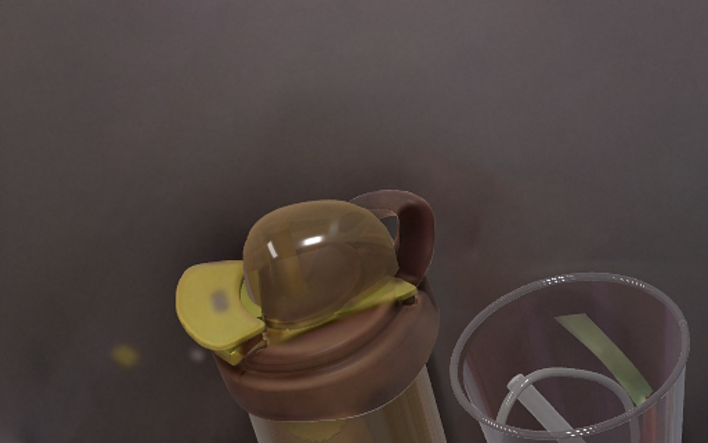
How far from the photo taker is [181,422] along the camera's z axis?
98.8 cm

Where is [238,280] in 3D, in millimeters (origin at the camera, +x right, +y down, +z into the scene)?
(-46, 24, 894)

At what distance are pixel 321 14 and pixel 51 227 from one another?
0.147m

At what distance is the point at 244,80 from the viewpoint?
886 mm

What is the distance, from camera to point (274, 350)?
0.869m

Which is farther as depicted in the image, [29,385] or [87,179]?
[29,385]

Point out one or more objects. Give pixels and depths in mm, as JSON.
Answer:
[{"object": "pale green paper strip", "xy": [639, 388], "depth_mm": 965}]

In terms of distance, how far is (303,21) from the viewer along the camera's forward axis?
873mm

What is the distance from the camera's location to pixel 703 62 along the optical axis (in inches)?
35.48

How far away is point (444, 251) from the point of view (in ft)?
3.101

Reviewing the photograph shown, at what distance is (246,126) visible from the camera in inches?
35.40

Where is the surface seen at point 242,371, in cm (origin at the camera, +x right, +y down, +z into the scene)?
(-4.4, 5.9, 87.8)

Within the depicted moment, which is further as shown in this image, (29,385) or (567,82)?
(29,385)

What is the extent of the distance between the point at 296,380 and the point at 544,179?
0.143 m

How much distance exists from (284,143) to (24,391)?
0.552 feet

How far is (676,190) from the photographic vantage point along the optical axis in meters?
0.938

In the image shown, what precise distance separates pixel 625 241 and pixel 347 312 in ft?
0.462
